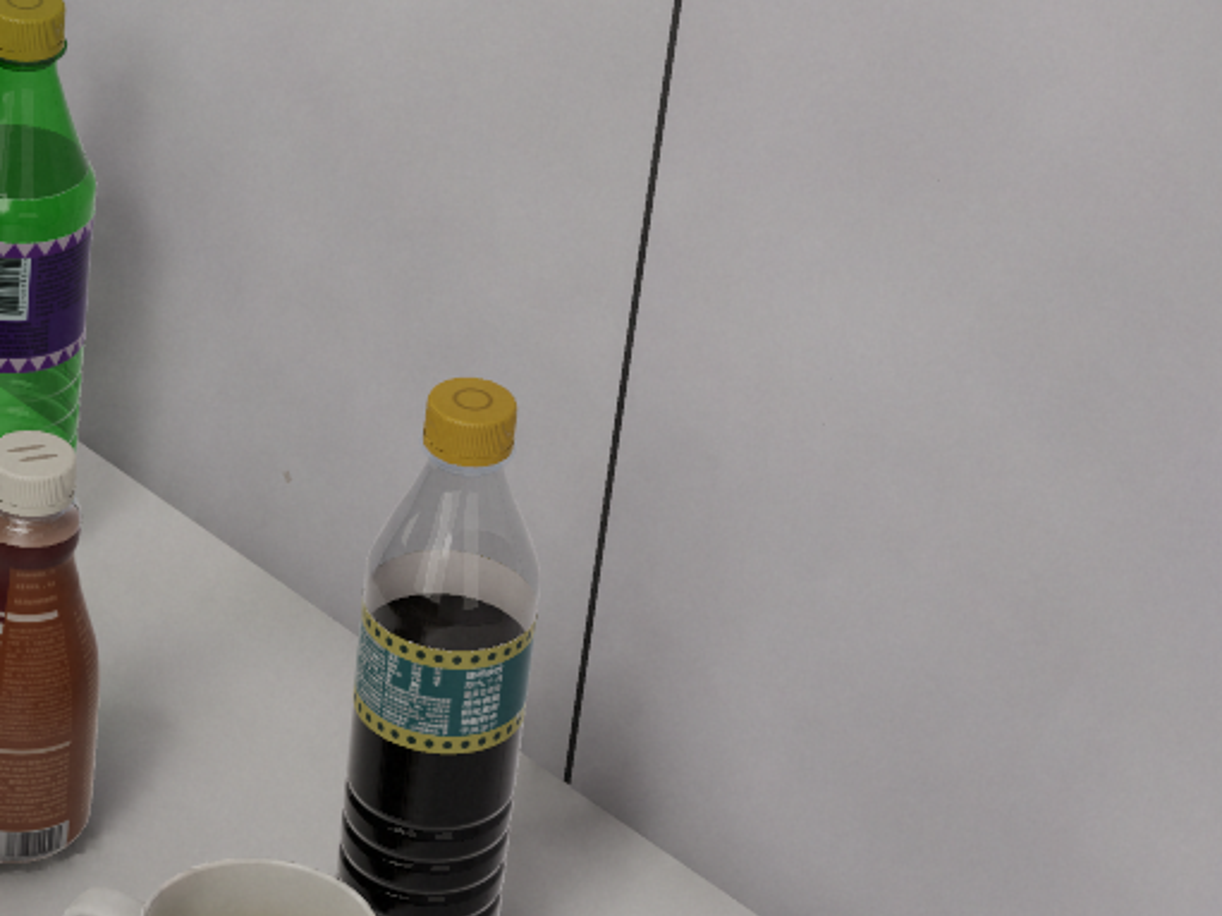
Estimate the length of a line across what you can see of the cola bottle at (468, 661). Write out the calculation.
Physical span ≈ 6.0 cm
Edge pixels: (356, 648), (530, 669)
Apparent span = sqrt((530 - 356)^2 + (669 - 648)^2) = 175 px
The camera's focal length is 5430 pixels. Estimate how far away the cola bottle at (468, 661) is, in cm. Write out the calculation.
Distance from the camera = focal length * physical span / apparent span = 5430 * 6.0 / 175 = 186.2 cm
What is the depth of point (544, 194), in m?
1.95
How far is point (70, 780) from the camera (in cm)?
194.8
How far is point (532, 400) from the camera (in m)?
1.99
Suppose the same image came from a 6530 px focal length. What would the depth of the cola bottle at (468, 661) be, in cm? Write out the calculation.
Distance from the camera = focal length * physical span / apparent span = 6530 * 6.0 / 175 = 223.9 cm
